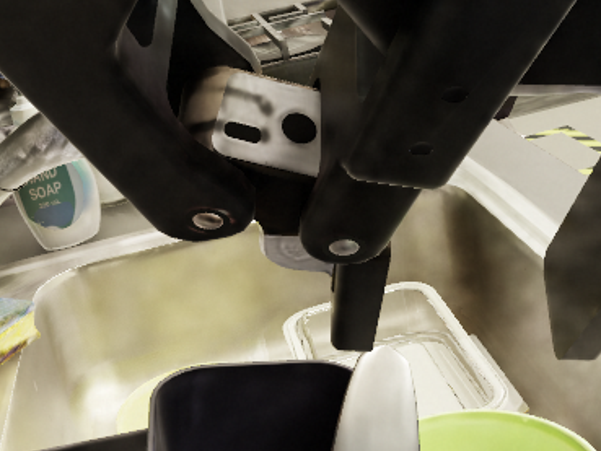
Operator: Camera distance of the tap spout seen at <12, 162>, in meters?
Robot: 0.405 m
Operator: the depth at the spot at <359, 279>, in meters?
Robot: 0.134 m
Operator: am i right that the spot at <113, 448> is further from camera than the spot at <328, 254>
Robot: yes
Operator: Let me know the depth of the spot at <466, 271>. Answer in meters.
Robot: 0.784 m
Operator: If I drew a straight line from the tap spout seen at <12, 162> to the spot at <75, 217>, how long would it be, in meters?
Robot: 0.389 m
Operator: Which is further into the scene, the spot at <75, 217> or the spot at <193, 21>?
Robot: the spot at <75, 217>
